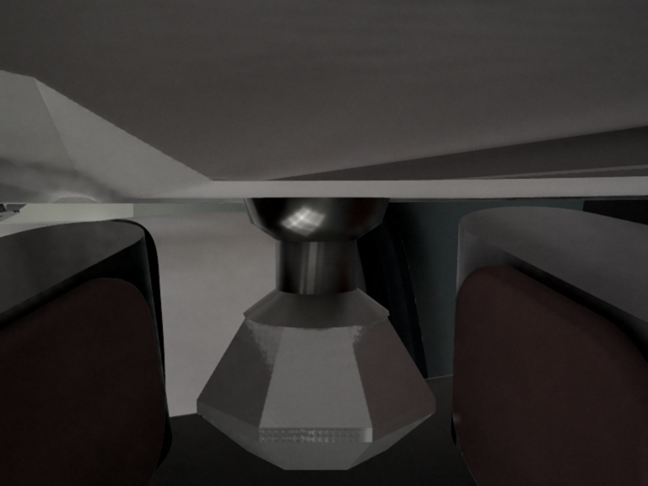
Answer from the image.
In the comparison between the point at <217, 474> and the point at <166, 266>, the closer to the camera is the point at <217, 474>.
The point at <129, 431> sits 6.7cm from the camera.
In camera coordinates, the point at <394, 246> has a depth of 117.8cm.
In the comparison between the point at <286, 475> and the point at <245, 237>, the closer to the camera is the point at <286, 475>.
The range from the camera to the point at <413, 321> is 112.9cm.
